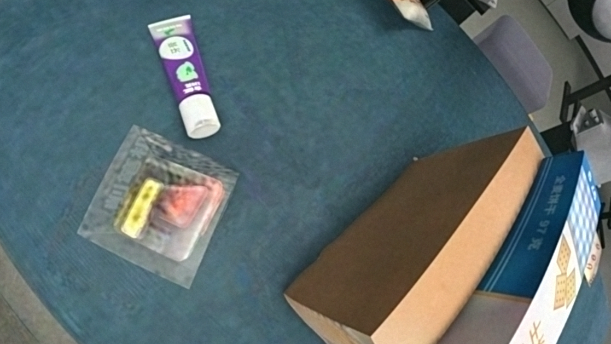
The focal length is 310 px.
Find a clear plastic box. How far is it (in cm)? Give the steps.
Pixel: (153, 219)
Opposite edges: (132, 262), (184, 146)
Size in pixels = sqrt((184 - 132)^2 + (262 - 146)^2) = 127 px
Real size: about 8.4 cm
Distance from the camera = focal length * real size / size in pixels = 310 * 8.4 / 127 = 20.5 cm
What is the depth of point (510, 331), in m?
0.112
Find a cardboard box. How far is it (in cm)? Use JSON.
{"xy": [433, 250], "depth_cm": 16.3}
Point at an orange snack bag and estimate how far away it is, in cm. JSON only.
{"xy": [409, 10], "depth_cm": 32.9}
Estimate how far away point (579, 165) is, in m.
0.147
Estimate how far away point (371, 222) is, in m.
0.280
